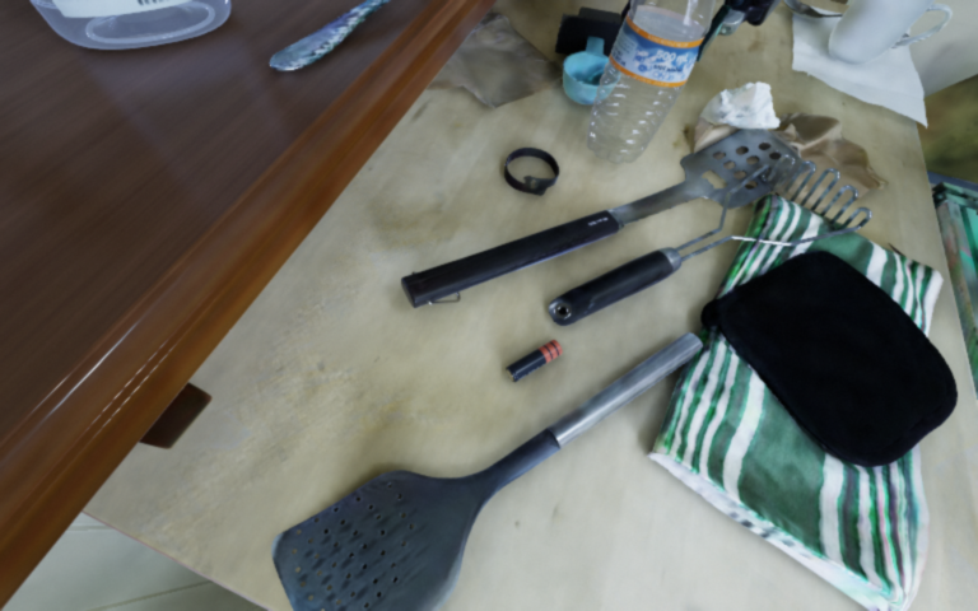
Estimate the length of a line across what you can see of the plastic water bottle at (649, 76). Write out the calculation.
True size ~ 7.2 cm
Endpoints: (608, 60), (681, 89)
Apparent size = sqrt((681 - 608)**2 + (89 - 60)**2) = 79 px
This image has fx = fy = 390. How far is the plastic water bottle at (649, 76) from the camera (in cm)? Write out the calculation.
Distance = focal length * true size / apparent size = 390 * 7.2 / 79 = 35.5 cm
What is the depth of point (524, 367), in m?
0.316
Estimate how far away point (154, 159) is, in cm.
20.4
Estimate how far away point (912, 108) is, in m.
0.534
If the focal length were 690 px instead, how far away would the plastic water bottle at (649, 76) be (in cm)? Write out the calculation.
Distance = focal length * true size / apparent size = 690 * 7.2 / 79 = 62.9 cm
